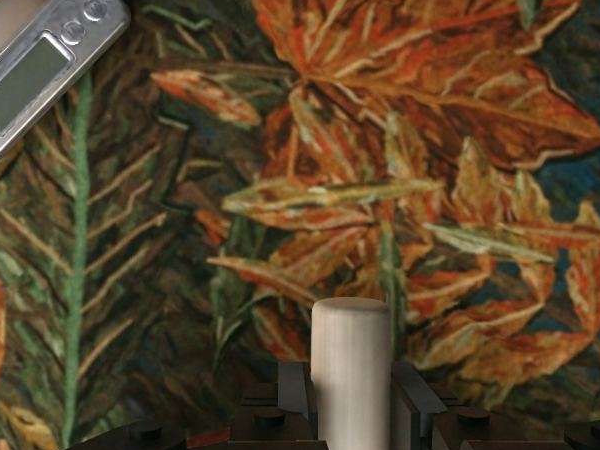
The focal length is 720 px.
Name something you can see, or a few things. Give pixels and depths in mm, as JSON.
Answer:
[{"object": "silver kitchen scale", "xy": [17, 78], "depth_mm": 284}]

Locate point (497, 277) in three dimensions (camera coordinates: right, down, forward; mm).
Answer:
(84, 22, 309)

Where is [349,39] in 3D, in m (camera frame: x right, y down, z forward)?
(0.021, -0.078, 0.301)

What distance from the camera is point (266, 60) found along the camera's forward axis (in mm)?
300

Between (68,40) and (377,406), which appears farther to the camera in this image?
(68,40)

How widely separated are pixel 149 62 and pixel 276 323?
0.123m

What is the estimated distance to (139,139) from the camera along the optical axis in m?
0.299

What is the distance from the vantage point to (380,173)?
0.997ft

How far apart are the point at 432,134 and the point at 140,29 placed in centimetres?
13.0

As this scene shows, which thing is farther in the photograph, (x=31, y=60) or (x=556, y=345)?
(x=556, y=345)

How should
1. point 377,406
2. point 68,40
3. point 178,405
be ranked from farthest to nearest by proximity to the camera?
point 178,405
point 68,40
point 377,406

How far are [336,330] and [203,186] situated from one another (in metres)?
0.181

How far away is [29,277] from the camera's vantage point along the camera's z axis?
11.81 inches

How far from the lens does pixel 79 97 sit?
29.7cm

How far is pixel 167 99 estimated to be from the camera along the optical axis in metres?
0.299

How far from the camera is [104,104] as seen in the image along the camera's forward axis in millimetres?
298

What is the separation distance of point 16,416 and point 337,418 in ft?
0.722

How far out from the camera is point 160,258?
30.2 centimetres
